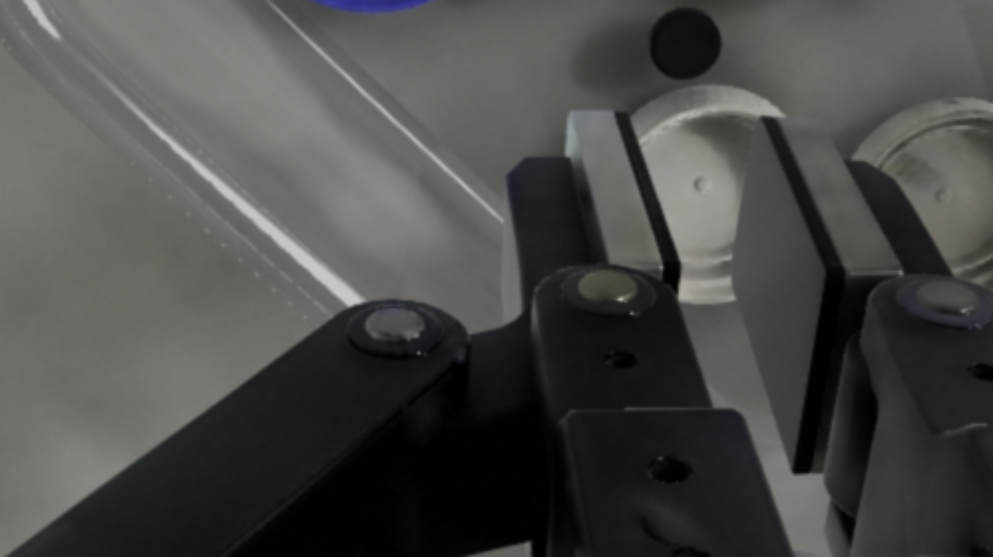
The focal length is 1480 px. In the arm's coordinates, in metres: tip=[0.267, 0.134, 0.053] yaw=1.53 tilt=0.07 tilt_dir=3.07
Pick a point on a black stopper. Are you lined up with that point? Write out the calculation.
Black stopper: at (699, 40)
Going straight down, the gripper lands at: (616, 38)
Error right in the image ≈ 0.010 m
Error up in the image ≈ 0.002 m
Image right, in the arm's axes = (cos(yaw), sin(yaw)) = (cos(1.53), sin(1.53)) = (0.041, 0.999)
Image up, in the arm's axes = (-sin(yaw), cos(yaw)) = (-0.999, 0.041)
Move = error right * image right + error up * image up = 0.010 * (0.041, 0.999) + 0.002 * (-0.999, 0.041) = (-0.002, 0.010) m
Target = tip + move = (0.267, 0.134) + (-0.002, 0.010) = (0.265, 0.144) m
Distance to move = sqrt((-0.002)^2 + 0.010^2) = 0.010 m
Lined up (within 0.02 m)? 0.010 < 0.02, so yes
